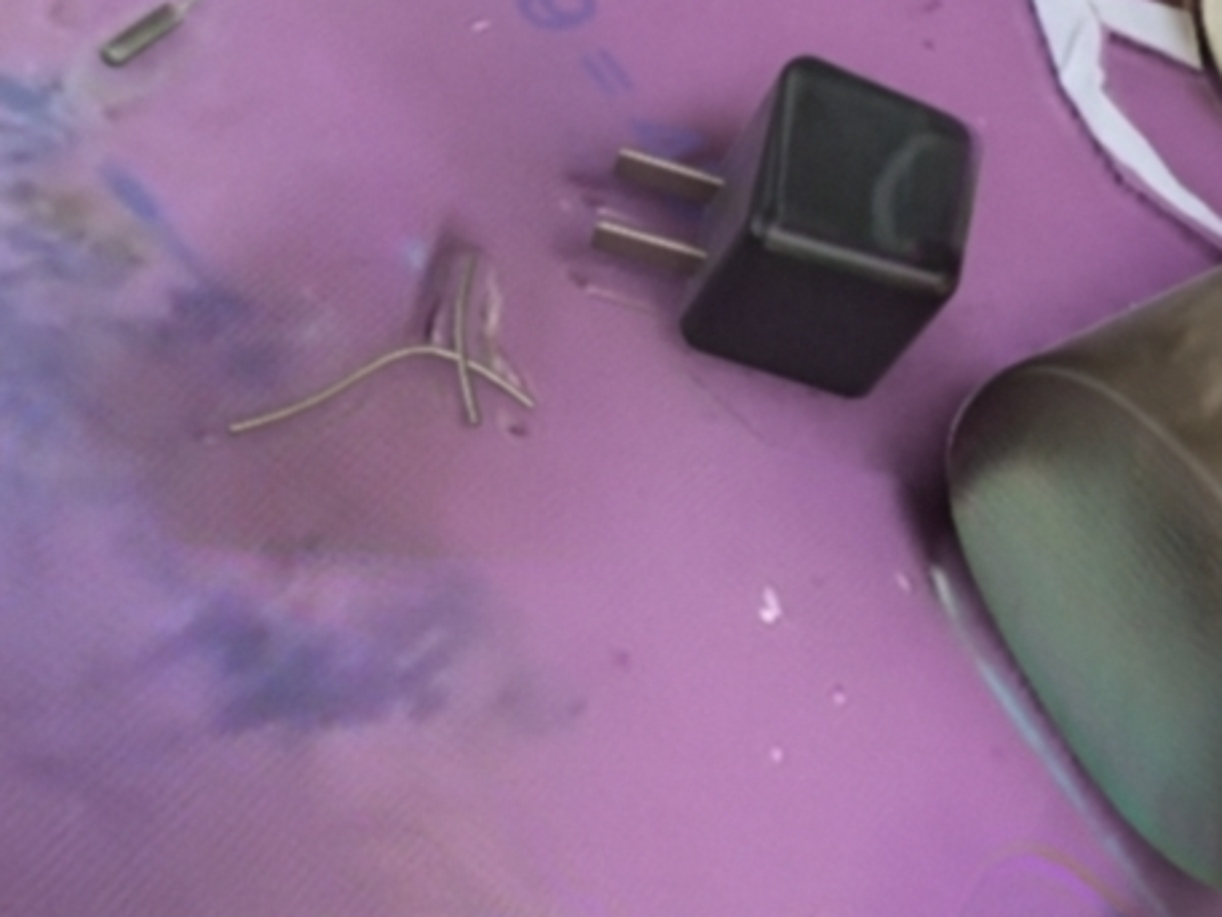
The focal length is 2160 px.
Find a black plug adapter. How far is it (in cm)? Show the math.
Pixel: (803, 276)
Opposite edges: (739, 365), (839, 67)
Size in pixels = sqrt((839 - 739)**2 + (365 - 67)**2) = 314 px
Real size ~ 4.1 cm
Depth = focal length * real size / size in pixels = 2160 * 4.1 / 314 = 28.2 cm
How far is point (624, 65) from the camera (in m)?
0.31
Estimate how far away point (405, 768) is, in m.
0.24
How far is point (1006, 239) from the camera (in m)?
0.32
